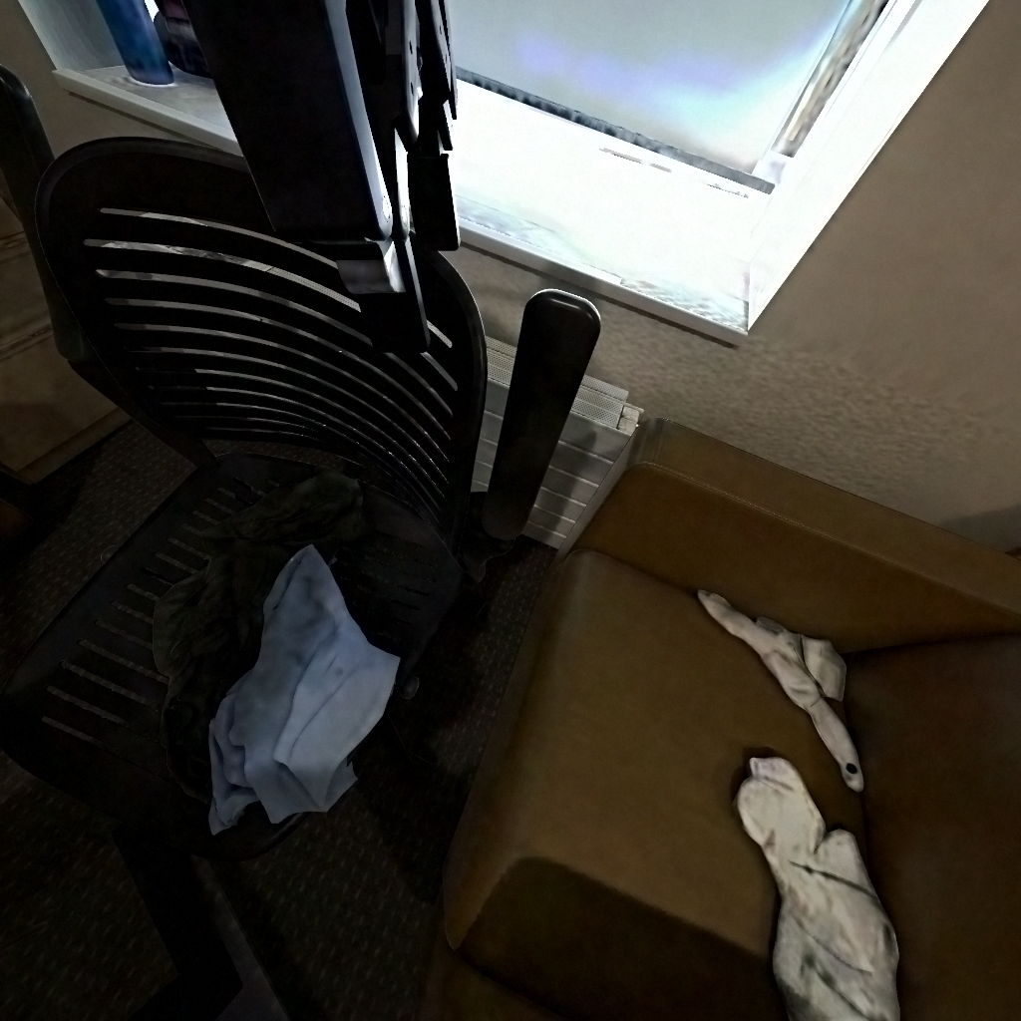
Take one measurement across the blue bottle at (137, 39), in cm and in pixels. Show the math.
Physical size ≈ 7.2 cm
Endpoints: (117, 49), (156, 31)
Size in pixels = √((156 − 117)² + (49 − 31)²) = 43 px
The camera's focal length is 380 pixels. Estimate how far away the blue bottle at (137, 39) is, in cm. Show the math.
Depth = focal length × physical size ÷ size in pixels = 380 × 7.2 ÷ 43 = 63.6 cm
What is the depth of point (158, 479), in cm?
109.8
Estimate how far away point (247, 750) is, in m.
0.40
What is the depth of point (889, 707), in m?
0.56
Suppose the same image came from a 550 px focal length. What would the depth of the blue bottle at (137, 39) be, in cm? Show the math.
Depth = focal length × physical size ÷ size in pixels = 550 × 7.2 ÷ 43 = 92.1 cm
